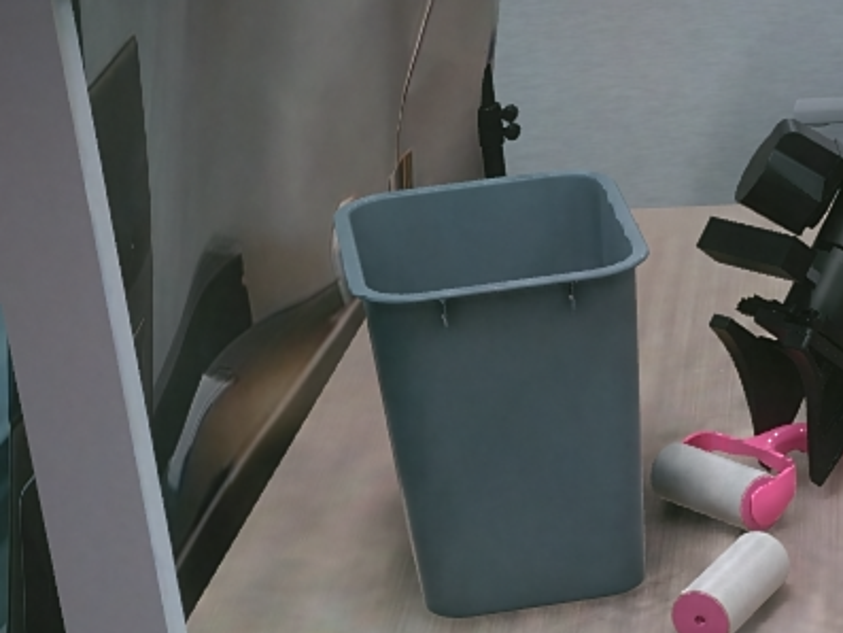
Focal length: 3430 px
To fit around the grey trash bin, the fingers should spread 0.17 meters.
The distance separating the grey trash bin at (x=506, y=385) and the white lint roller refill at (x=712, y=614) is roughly 0.20 meters.
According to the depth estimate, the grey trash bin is 2.27 meters from the camera.
